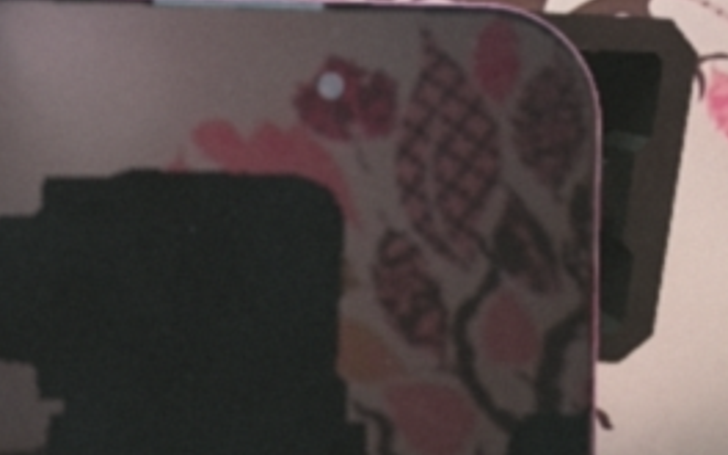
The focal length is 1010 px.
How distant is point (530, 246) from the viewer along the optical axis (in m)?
0.101

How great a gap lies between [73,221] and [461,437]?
4.2 centimetres

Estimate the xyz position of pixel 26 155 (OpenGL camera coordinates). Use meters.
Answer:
(-0.032, 0.007, -0.092)

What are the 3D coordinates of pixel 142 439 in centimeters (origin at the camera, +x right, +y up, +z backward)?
(-2.1, -2.0, -9.2)

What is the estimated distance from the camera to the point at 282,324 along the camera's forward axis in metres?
0.095

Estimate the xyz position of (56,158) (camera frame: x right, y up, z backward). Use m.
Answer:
(-0.029, 0.007, -0.093)

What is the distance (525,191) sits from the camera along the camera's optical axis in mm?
101

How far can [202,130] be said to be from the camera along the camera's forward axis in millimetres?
95

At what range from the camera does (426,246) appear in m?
0.099

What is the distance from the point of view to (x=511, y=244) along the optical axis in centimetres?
10.0

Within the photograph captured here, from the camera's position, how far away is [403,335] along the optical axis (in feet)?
0.320

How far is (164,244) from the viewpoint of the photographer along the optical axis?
94mm

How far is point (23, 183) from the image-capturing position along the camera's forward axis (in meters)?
0.092
